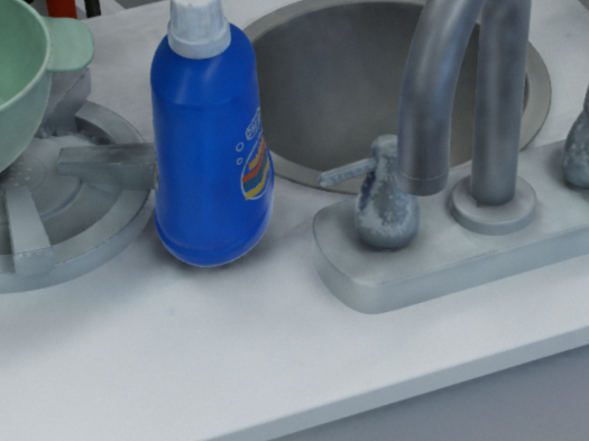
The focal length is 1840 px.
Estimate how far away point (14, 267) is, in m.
0.787
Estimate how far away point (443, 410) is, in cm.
77.7
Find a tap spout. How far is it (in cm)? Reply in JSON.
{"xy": [495, 97], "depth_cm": 74.3}
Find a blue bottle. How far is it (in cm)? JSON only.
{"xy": [210, 186], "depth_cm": 75.4}
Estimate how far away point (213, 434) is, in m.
0.728
